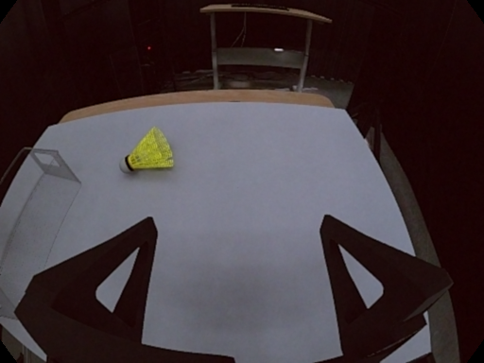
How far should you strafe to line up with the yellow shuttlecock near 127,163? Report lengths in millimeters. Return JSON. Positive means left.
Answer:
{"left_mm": 158}
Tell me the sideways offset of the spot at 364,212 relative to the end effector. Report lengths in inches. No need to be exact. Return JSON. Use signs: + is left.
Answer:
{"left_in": -7}
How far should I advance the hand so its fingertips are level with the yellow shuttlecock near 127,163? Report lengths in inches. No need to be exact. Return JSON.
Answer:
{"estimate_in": 6}
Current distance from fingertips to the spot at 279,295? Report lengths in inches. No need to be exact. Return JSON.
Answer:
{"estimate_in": 5}
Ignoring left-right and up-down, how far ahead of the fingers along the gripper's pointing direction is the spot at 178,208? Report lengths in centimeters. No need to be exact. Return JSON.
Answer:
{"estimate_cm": 11}
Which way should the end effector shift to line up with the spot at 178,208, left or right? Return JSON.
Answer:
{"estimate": "left"}
